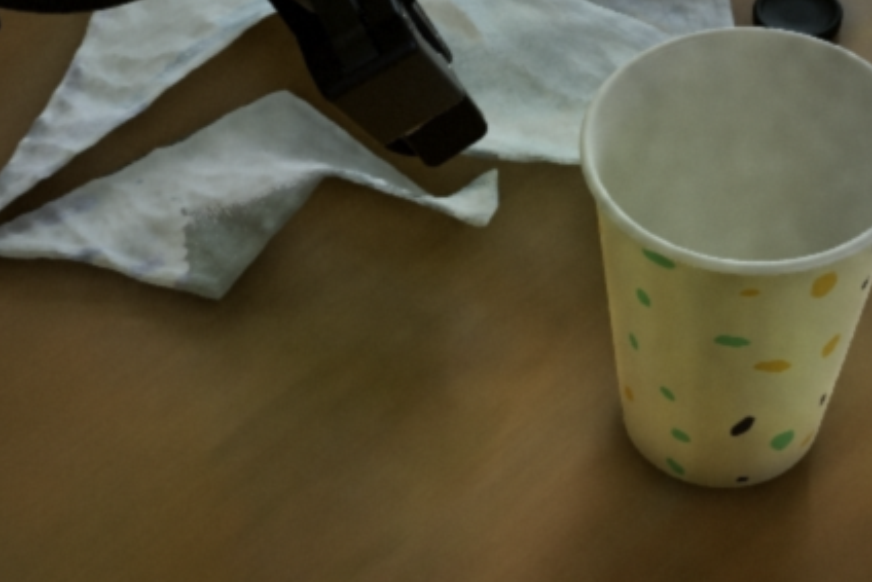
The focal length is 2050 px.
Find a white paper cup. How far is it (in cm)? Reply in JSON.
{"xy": [770, 210], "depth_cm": 60.5}
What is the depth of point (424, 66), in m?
0.522
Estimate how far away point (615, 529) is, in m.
0.599
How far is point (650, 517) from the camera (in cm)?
60.2
